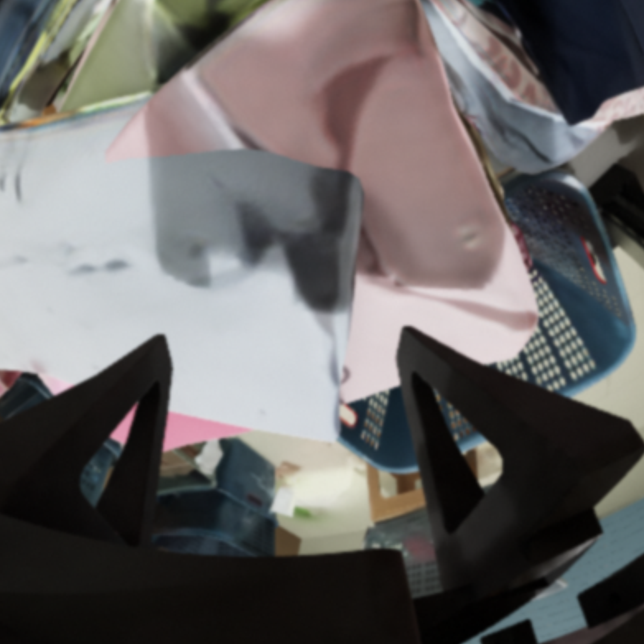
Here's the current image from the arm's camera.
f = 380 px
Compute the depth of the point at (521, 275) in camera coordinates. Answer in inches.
It's 5.4 in away.
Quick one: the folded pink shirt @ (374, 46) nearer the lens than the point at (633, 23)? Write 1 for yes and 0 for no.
1
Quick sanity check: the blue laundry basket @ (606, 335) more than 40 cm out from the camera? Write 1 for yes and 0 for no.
1
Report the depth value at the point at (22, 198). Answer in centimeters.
Roughly 13.1 cm from the viewpoint.
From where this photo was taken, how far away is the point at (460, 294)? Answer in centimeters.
The depth is 14.3 cm.
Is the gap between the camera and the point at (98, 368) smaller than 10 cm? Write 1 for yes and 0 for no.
0
